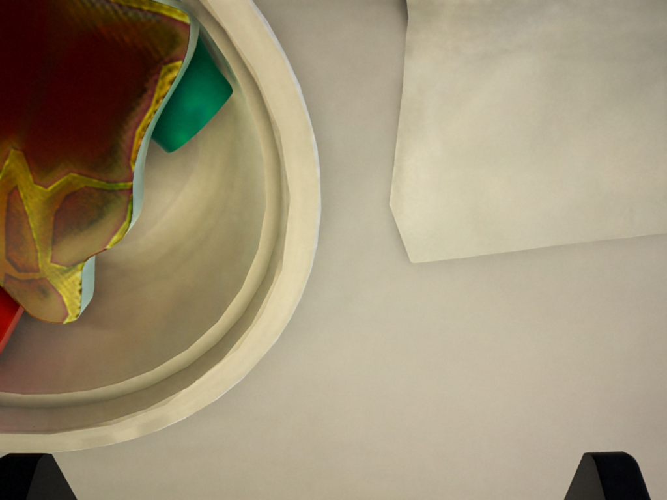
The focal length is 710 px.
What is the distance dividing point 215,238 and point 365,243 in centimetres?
5.3

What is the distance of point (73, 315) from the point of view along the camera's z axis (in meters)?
0.183

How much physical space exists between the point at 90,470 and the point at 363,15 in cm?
20.4

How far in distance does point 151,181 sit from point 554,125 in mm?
128

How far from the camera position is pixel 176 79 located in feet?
0.522

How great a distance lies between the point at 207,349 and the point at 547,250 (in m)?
0.124

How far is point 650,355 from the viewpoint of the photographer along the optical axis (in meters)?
0.273

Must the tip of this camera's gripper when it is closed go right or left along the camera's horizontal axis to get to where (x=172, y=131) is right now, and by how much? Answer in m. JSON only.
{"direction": "left", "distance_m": 0.038}

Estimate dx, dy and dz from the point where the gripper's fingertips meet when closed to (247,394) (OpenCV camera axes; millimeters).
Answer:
(-30, 27, 157)

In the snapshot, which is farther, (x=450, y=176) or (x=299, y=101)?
(x=450, y=176)

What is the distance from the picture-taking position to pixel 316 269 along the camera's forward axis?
24.5 centimetres

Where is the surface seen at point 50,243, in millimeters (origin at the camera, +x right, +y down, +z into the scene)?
(-70, -2, 175)

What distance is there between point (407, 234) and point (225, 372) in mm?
82

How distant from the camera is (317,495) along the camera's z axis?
0.979ft

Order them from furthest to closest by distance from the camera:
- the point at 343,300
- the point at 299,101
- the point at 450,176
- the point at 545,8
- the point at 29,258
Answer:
the point at 343,300 > the point at 450,176 > the point at 545,8 > the point at 29,258 > the point at 299,101

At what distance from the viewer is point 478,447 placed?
0.291 metres

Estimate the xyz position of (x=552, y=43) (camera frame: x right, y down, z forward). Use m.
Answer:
(0.065, -0.062, 0.211)

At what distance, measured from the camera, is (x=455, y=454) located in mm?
292

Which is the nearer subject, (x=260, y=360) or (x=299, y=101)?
(x=299, y=101)

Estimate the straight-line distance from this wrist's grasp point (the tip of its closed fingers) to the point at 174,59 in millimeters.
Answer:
87

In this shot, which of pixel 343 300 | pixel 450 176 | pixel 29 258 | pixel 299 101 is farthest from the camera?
pixel 343 300

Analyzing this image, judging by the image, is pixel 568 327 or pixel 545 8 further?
pixel 568 327

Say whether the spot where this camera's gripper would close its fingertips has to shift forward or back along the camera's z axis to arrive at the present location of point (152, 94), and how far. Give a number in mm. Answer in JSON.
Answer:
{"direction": "forward", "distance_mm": 45}

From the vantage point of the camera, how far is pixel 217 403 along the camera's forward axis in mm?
271

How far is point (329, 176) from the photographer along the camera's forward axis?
0.750ft

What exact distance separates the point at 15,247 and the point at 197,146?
6.2cm

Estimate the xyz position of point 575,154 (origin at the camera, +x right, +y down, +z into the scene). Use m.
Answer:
(0.078, -0.031, 0.230)
